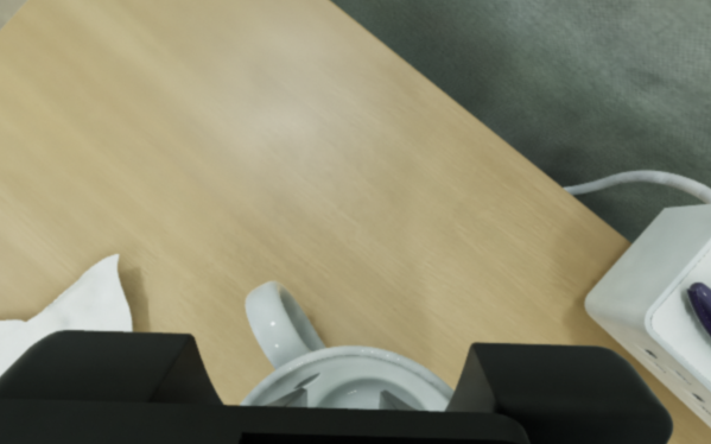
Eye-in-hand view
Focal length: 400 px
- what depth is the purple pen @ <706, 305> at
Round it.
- 16 centimetres
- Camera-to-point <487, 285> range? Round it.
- 24 centimetres
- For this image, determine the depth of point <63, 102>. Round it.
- 24 centimetres
